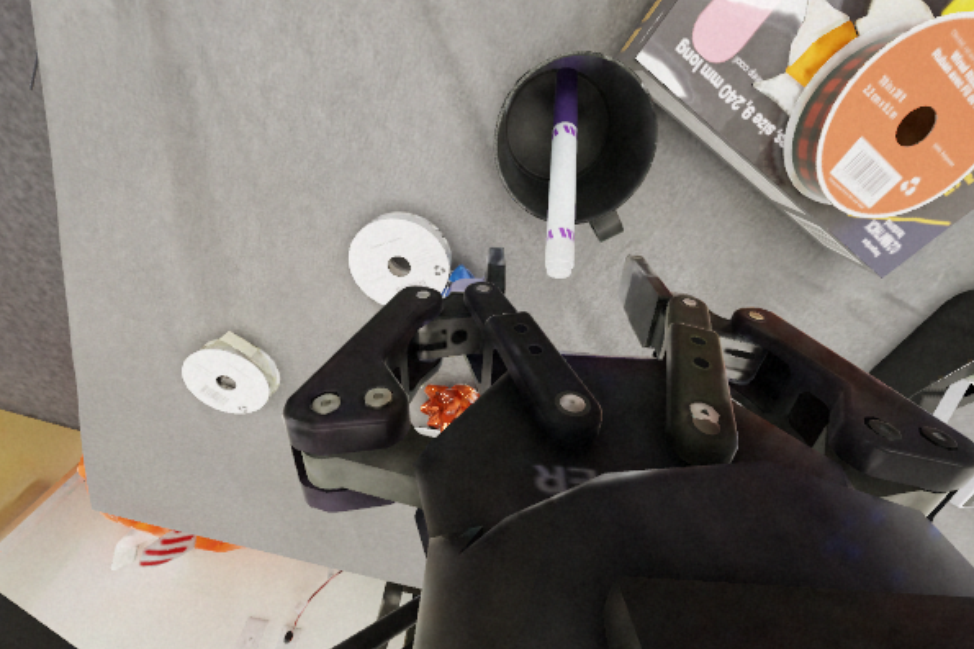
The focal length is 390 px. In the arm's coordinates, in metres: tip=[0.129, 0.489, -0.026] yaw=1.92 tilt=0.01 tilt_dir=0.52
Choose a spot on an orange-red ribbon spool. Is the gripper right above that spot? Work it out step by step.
Orange-red ribbon spool: pixel (888, 113)
Where the gripper would land: (557, 251)
Error right in the picture ≈ 0.168 m
Error up in the picture ≈ 0.070 m
Picture right, in the arm's axes = (cos(yaw), sin(yaw)) = (cos(1.92), sin(1.92)) = (-0.342, 0.940)
Picture up, in the arm's axes = (-sin(yaw), cos(yaw)) = (-0.940, -0.342)
Move = error right × picture right + error up × picture up = 0.168 × (-0.342, 0.940) + 0.070 × (-0.940, -0.342) = (-0.123, 0.134) m
Goal = tip + move = (0.129, 0.489) + (-0.123, 0.134) = (0.006, 0.623) m
Distance to move = √((-0.123)² + 0.134²) = 0.182 m
Lined up (within 0.02 m)? 0.182 ≥ 0.02, so no
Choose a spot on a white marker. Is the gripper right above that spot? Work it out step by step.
White marker: pixel (562, 136)
Where the gripper would land: (557, 251)
Error right in the picture ≈ 0.003 m
Error up in the picture ≈ 0.047 m
Picture right, in the arm's axes = (cos(yaw), sin(yaw)) = (cos(1.92), sin(1.92)) = (-0.342, 0.940)
Picture up, in the arm's axes = (-sin(yaw), cos(yaw)) = (-0.940, -0.342)
Move = error right × picture right + error up × picture up = 0.003 × (-0.342, 0.940) + 0.047 × (-0.940, -0.342) = (-0.045, -0.013) m
Goal = tip + move = (0.129, 0.489) + (-0.045, -0.013) = (0.084, 0.476) m
Distance to move = √((-0.045)² + (-0.013)²) = 0.047 m
Lined up (within 0.02 m)? 0.047 ≥ 0.02, so no
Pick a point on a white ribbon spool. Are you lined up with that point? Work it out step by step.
White ribbon spool: pixel (213, 372)
Where the gripper would land: (557, 251)
Error right in the picture ≈ -0.295 m
Error up in the picture ≈ -0.197 m
Picture right, in the arm's axes = (cos(yaw), sin(yaw)) = (cos(1.92), sin(1.92)) = (-0.342, 0.940)
Picture up, in the arm's axes = (-sin(yaw), cos(yaw)) = (-0.940, -0.342)
Move = error right × picture right + error up × picture up = -0.295 × (-0.342, 0.940) + (-0.197) × (-0.940, -0.342) = (0.286, -0.210) m
Goal = tip + move = (0.129, 0.489) + (0.286, -0.210) = (0.415, 0.279) m
Distance to move = √(0.286² + (-0.210)²) = 0.355 m
Lined up (within 0.02 m)? 0.355 ≥ 0.02, so no
